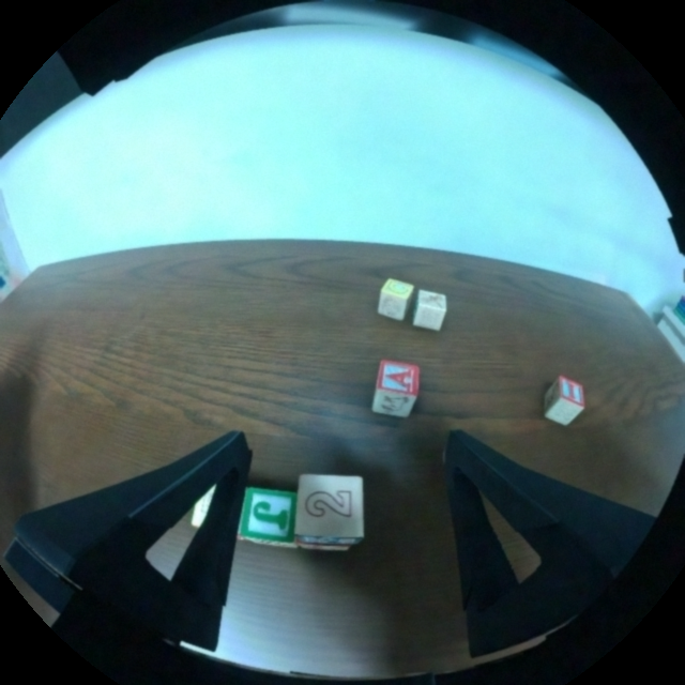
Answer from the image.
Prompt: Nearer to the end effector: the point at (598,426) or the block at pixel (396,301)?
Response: block at pixel (396,301)

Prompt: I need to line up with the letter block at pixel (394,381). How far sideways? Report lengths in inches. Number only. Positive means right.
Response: +1.4

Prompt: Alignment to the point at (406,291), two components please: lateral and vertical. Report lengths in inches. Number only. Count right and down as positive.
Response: +2.4, -0.3

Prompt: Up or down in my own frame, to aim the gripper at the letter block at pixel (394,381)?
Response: down

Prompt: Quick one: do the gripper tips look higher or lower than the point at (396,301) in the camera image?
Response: lower

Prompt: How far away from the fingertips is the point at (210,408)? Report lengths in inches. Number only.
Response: 6.3

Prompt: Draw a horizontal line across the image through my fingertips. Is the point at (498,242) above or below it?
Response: above

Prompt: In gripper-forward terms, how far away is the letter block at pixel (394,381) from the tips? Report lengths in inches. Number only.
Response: 4.1

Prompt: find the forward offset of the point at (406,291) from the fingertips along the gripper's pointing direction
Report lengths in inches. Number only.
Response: 8.6

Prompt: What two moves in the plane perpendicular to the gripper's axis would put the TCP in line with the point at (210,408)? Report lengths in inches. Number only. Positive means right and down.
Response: -4.4, +2.4

